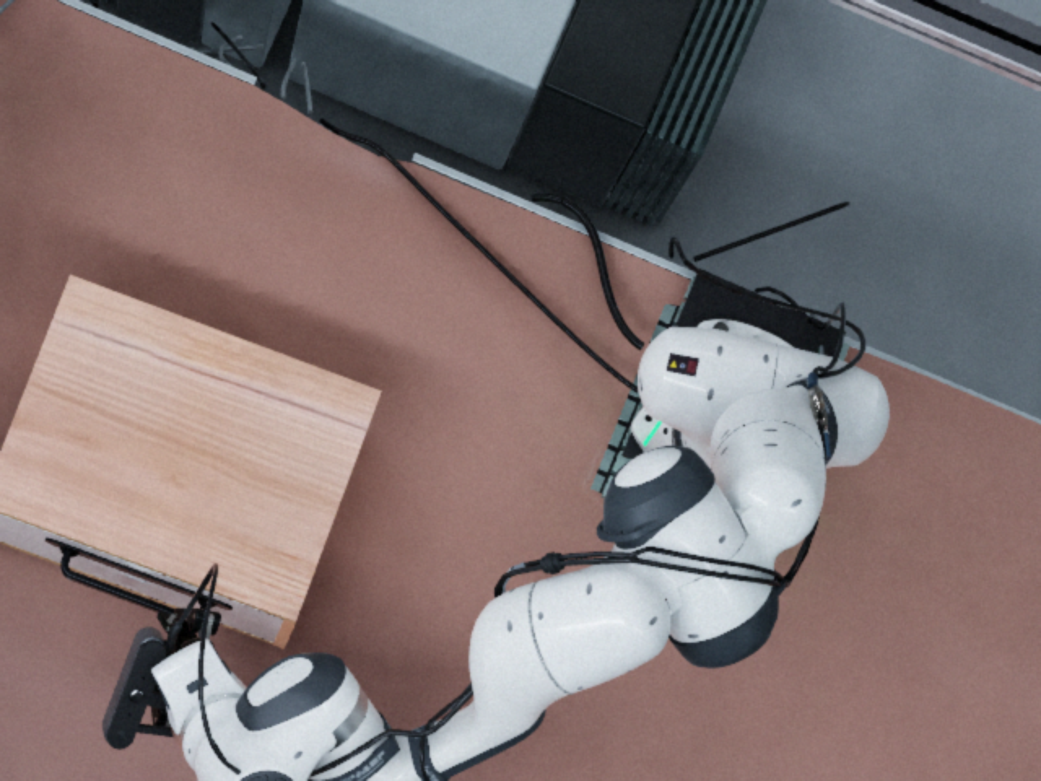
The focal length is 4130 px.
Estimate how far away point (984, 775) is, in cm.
447.9
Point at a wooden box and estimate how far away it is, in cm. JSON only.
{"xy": [116, 412], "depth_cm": 423.7}
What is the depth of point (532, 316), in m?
4.52
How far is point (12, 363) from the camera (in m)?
4.45
